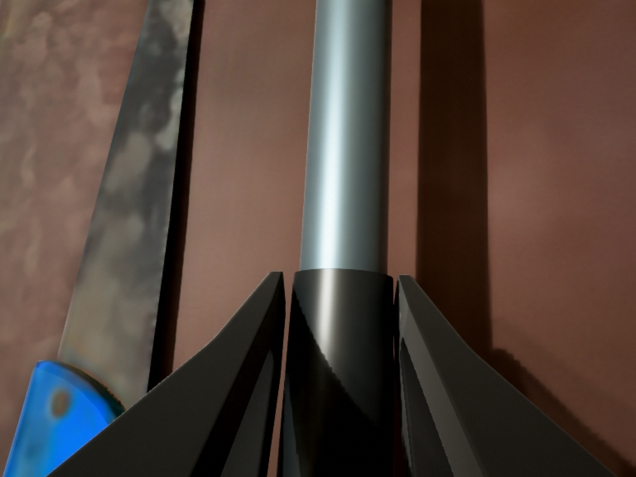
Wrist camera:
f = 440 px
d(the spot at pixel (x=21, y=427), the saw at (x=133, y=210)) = 9 centimetres
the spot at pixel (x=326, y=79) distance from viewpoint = 11 centimetres
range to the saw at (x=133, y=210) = 18 centimetres
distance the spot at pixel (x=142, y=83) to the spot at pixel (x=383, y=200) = 14 centimetres
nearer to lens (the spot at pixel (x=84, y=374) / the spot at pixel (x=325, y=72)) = the spot at pixel (x=325, y=72)
